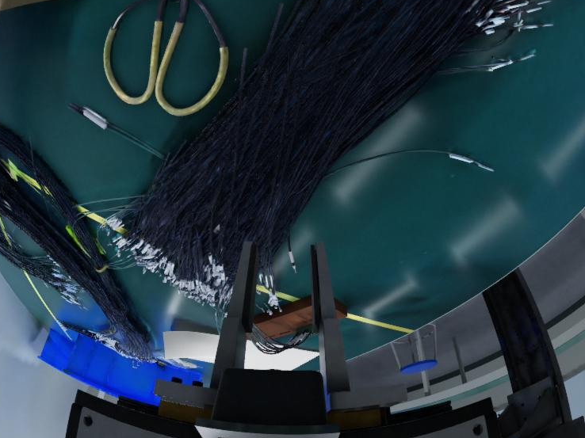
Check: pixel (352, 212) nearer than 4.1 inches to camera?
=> No.
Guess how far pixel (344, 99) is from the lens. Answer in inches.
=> 4.7 inches.
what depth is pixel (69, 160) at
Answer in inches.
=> 6.7 inches.
